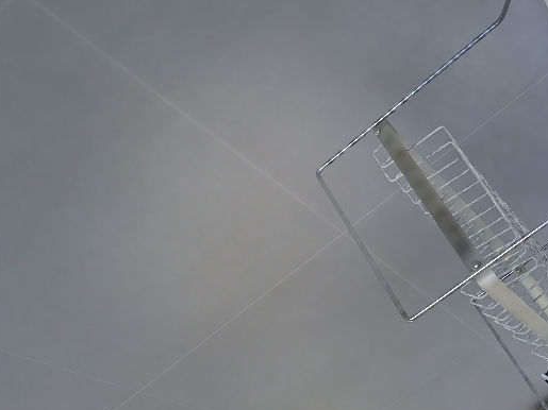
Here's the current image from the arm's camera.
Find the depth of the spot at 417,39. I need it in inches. 37.0 inches
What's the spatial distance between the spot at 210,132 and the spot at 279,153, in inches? 4.2 inches
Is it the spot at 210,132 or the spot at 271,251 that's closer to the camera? the spot at 210,132
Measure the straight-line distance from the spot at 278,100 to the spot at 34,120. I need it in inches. 10.4 inches
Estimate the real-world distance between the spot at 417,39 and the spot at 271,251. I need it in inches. 13.7 inches
